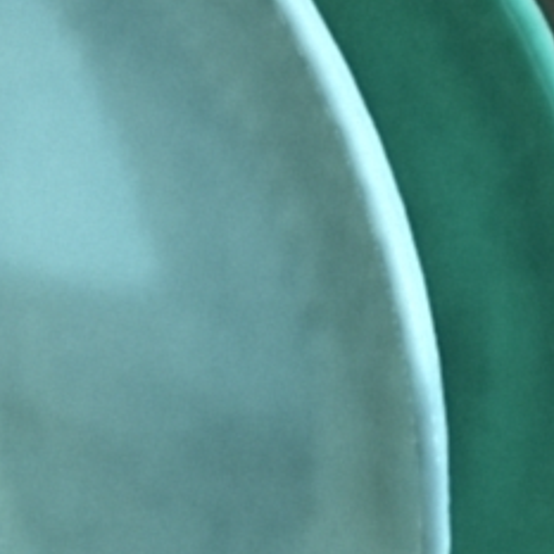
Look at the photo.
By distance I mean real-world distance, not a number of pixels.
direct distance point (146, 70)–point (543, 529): 6 cm
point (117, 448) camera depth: 15 cm
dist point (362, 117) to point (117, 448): 6 cm
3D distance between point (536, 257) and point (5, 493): 7 cm
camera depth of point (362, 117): 10 cm
